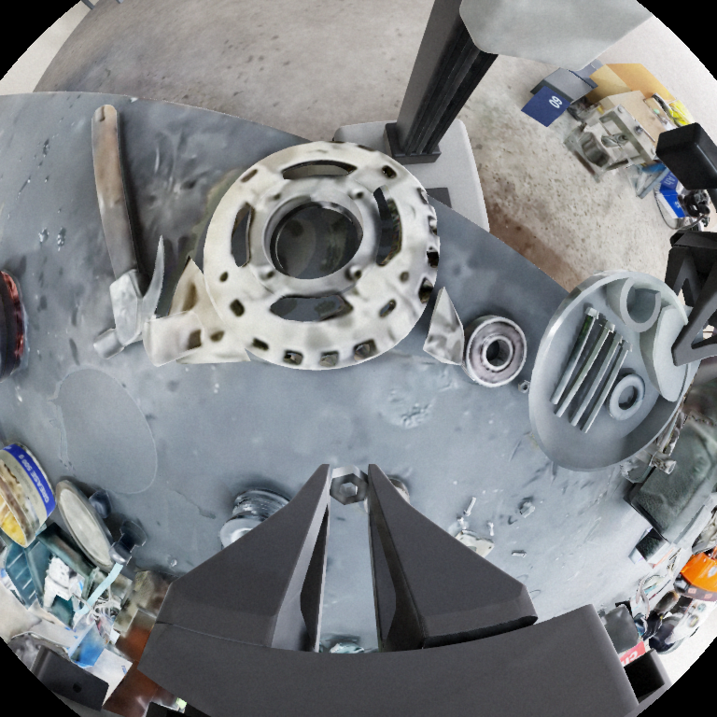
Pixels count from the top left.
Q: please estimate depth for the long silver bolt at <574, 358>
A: 14.1 cm
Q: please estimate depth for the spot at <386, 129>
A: 77.7 cm
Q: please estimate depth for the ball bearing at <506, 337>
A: 18.6 cm
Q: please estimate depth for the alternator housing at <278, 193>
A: 13.2 cm
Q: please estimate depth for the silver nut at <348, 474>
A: 10.2 cm
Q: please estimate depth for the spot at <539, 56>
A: 19.9 cm
